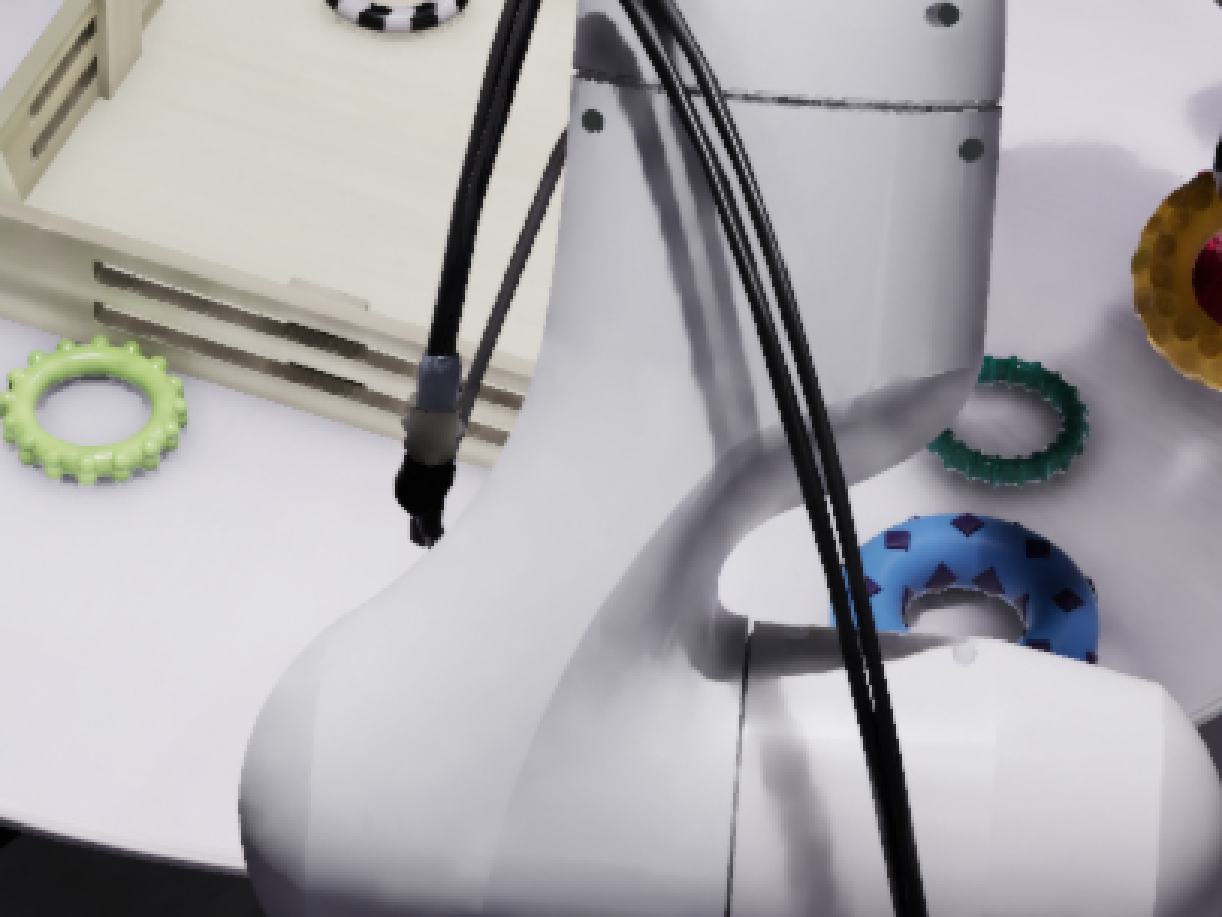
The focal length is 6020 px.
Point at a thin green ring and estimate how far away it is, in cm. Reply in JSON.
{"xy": [1060, 396], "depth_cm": 221.8}
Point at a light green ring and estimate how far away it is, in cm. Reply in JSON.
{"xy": [104, 354], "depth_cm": 218.2}
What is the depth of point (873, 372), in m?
1.502
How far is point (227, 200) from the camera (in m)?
2.255
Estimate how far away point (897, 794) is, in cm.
143.8
